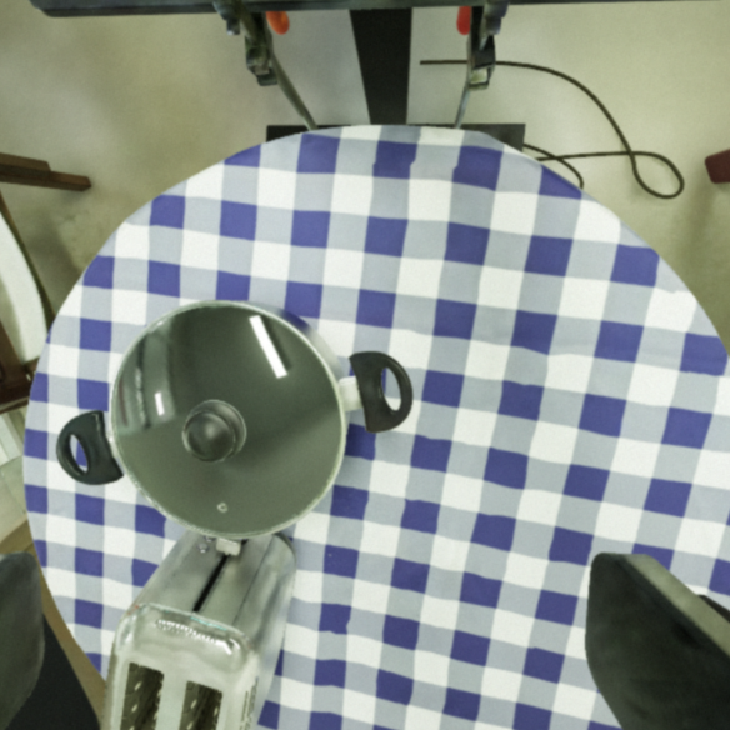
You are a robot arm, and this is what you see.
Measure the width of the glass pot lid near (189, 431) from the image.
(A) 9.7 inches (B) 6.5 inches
A
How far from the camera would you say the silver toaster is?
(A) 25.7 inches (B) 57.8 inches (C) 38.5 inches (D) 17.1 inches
D
